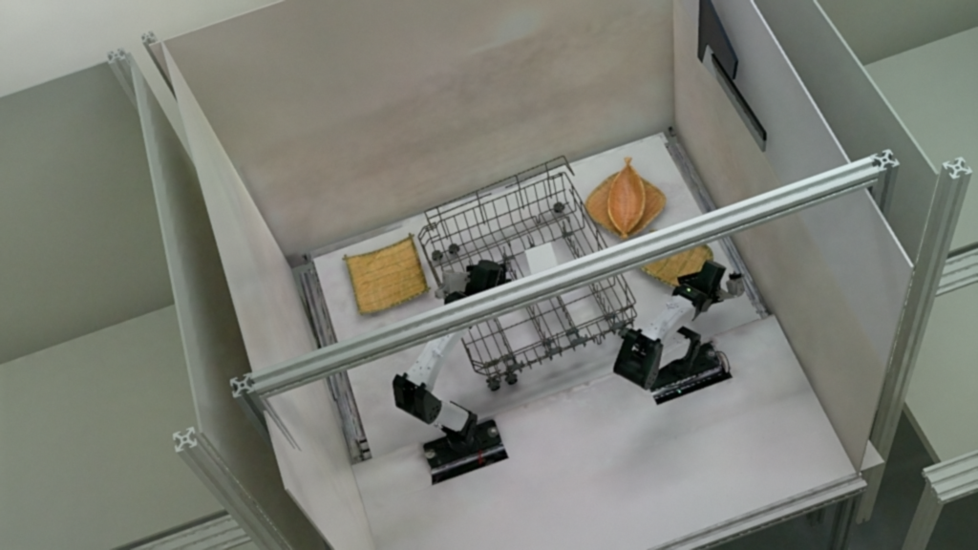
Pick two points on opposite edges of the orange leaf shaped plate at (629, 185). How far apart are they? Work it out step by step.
Actual size ≈ 11.0 cm
Edge pixels: (607, 198), (645, 198)
Apparent size = 645 - 607 = 38 px
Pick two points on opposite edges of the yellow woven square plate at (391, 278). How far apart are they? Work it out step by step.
Actual size ≈ 20.7 cm
Edge pixels: (352, 285), (421, 264)
Apparent size = √((421 - 352)² + (285 - 264)²) = 72 px
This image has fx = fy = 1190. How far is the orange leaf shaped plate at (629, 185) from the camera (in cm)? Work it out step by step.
Distance = focal length × actual size / apparent size = 1190 × 11.0 / 38 = 344.5 cm
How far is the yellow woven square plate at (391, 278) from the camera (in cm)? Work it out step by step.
Distance = focal length × actual size / apparent size = 1190 × 20.7 / 72 = 342.1 cm
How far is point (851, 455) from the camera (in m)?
2.91
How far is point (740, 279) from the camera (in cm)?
310.5
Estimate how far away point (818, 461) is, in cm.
295.0
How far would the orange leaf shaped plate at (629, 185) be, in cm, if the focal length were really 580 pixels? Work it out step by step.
Distance = focal length × actual size / apparent size = 580 × 11.0 / 38 = 167.9 cm
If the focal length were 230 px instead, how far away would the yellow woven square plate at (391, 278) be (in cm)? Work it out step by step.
Distance = focal length × actual size / apparent size = 230 × 20.7 / 72 = 66.1 cm
